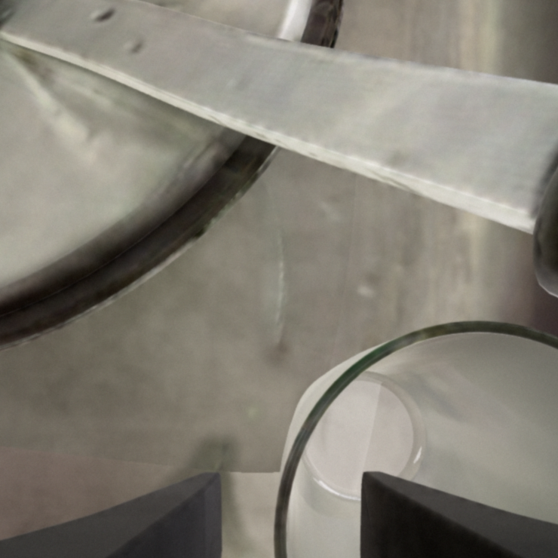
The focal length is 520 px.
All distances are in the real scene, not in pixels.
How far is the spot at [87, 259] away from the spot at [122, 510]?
0.074 m
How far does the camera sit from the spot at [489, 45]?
0.200 m
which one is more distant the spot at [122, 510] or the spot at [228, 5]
The spot at [228, 5]
